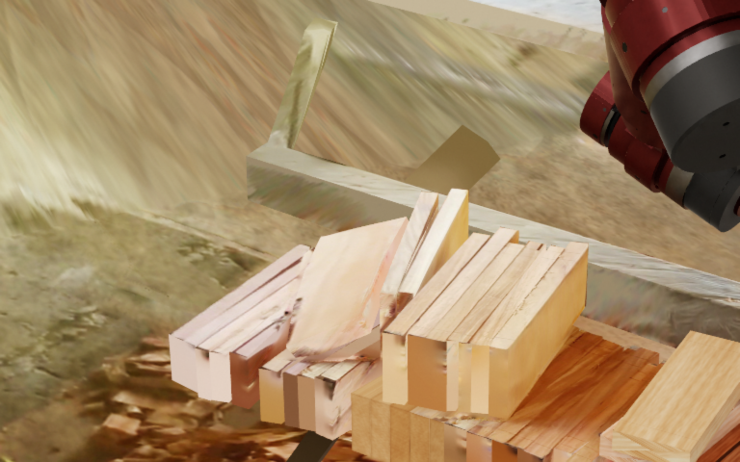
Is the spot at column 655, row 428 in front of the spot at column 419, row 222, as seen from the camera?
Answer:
Yes
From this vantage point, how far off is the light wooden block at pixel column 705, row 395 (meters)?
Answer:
1.85
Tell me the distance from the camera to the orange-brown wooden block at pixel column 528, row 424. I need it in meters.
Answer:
1.92
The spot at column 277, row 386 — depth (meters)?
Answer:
2.04
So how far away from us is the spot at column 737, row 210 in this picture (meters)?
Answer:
1.56
